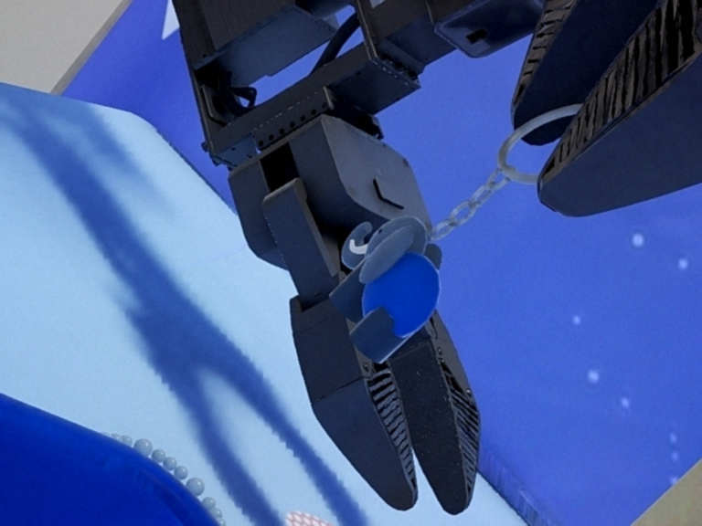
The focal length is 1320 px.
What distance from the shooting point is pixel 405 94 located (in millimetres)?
616

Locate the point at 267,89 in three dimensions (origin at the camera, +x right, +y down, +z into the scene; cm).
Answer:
(-5.3, -11.1, 84.1)

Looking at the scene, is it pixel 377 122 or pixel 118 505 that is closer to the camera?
pixel 118 505

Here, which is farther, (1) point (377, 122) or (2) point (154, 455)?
(1) point (377, 122)

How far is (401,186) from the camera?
2.003 feet

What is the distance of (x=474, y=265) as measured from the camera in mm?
779

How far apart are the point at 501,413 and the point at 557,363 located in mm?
48

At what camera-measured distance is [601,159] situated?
0.257 meters

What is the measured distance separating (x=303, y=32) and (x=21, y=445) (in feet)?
1.346

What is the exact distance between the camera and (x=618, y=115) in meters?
0.249

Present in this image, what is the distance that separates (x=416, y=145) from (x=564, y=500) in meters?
0.227

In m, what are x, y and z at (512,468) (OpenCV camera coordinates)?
(0.096, 0.122, 0.785)

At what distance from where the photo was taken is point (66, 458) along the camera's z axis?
265 mm

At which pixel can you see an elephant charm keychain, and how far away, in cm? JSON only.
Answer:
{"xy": [375, 299], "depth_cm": 28.6}

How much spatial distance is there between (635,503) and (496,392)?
102mm

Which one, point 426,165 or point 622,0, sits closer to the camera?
point 622,0

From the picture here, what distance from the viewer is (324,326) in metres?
0.536

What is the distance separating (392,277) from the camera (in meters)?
0.285
